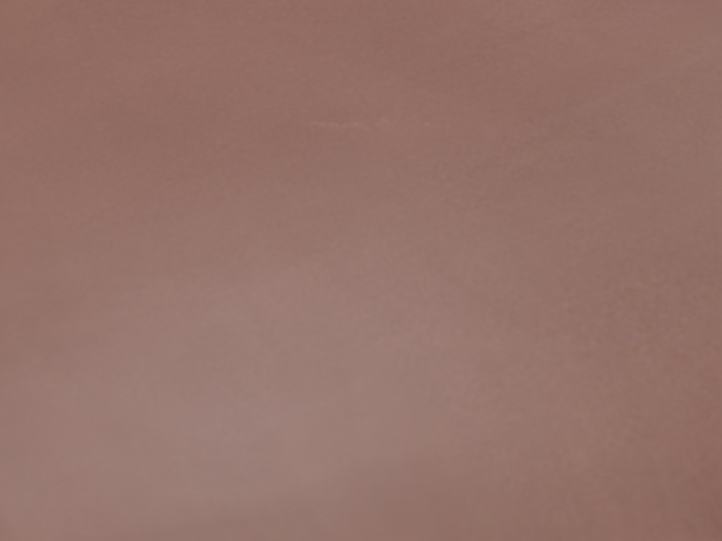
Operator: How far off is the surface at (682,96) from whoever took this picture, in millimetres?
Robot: 529
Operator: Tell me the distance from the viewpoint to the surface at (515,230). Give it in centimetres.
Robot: 48.4
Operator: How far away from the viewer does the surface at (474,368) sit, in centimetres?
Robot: 44.4
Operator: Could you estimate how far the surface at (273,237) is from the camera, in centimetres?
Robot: 48.4
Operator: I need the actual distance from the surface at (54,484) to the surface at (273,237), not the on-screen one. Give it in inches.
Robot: 7.2
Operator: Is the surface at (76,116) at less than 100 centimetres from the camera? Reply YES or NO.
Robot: YES.
